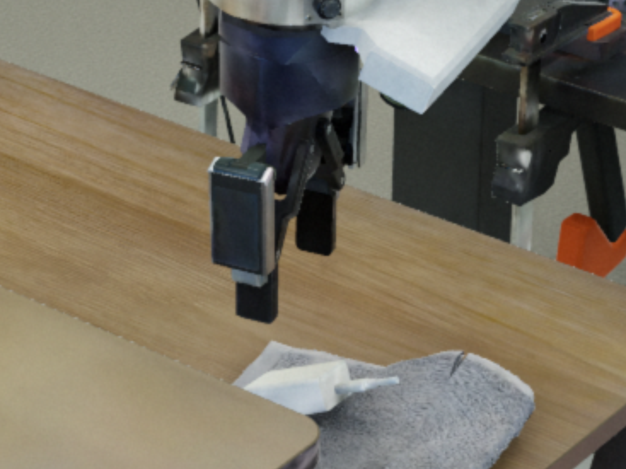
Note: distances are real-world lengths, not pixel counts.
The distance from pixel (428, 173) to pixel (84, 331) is 0.63 m.
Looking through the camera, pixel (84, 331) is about 1.37 m away.
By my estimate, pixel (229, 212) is 1.39 m from the camera.
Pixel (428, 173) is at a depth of 1.96 m.
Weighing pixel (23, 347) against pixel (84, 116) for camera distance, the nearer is pixel (23, 347).
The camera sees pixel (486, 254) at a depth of 1.70 m.
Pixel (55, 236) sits 1.72 m from the camera.
